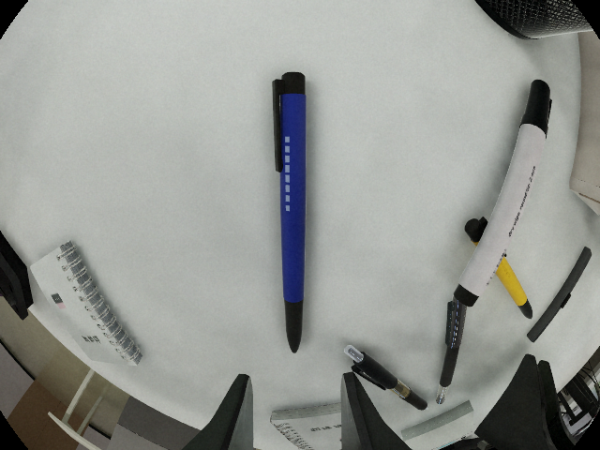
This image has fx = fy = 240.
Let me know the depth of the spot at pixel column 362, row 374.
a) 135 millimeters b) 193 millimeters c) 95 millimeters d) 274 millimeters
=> a
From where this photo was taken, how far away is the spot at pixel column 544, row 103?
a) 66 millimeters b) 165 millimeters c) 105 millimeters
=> a
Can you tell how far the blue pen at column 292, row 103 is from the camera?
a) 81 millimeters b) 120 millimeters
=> a
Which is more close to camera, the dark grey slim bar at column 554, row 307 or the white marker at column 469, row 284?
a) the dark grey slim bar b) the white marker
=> b
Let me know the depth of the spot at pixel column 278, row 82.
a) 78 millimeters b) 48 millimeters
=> a
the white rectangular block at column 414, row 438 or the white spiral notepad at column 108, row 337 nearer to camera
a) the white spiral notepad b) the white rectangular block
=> a
